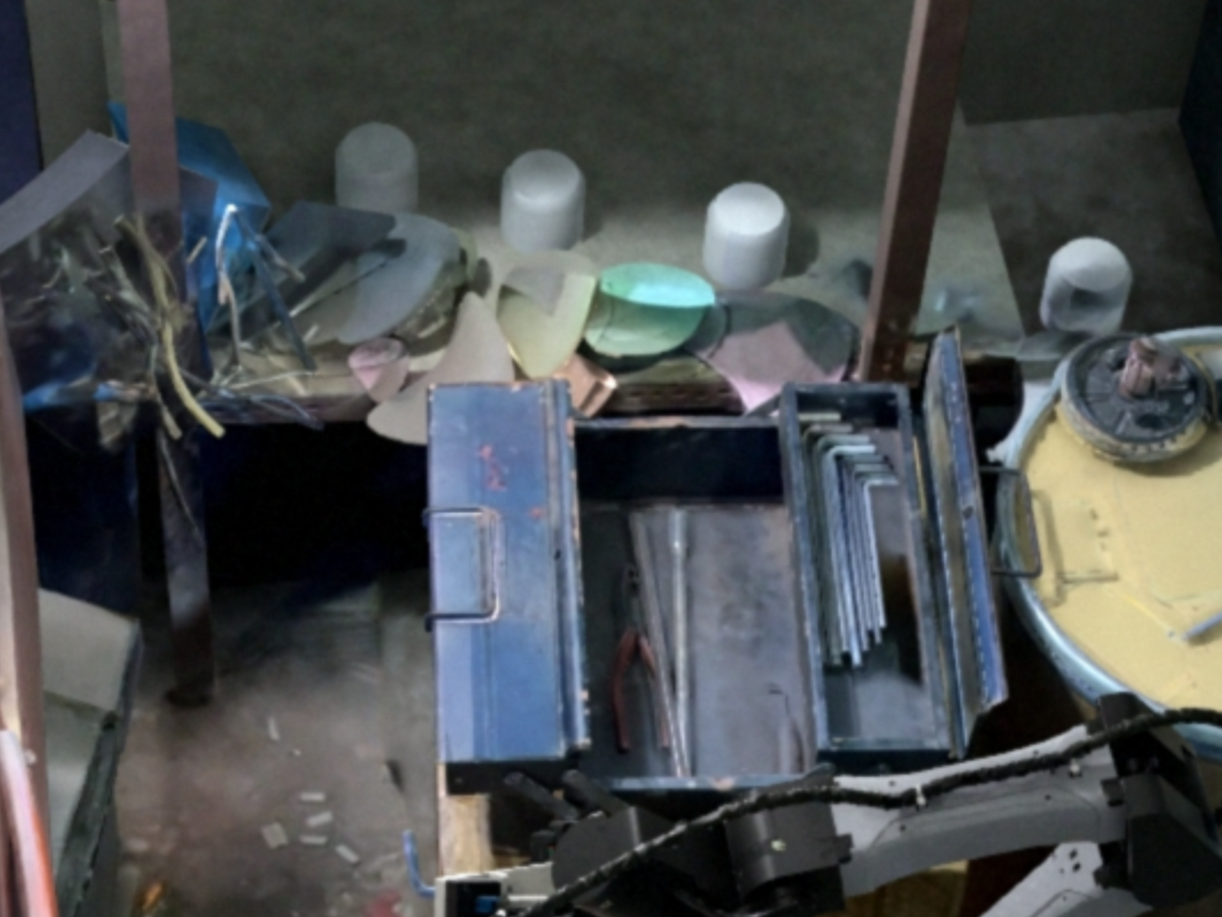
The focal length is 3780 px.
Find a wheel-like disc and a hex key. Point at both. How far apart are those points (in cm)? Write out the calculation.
Wheel-like disc: pixel (1140, 403), depth ≈ 295.5 cm
Hex key: pixel (828, 426), depth ≈ 304.4 cm
Difference in the image plane ≈ 24.0 cm
Depth difference = 304.4 - 295.5 = 8.9 cm
Total distance = √(difference in the image plane² + depth difference²) = √(24.0² + 8.9²) = 25.6 cm
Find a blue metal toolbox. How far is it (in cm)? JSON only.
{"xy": [520, 506], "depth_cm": 293.1}
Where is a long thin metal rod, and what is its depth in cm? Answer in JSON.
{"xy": [667, 704], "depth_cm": 299.4}
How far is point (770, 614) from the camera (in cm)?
307.5
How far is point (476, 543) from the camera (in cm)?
290.9
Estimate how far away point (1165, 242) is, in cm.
388.6
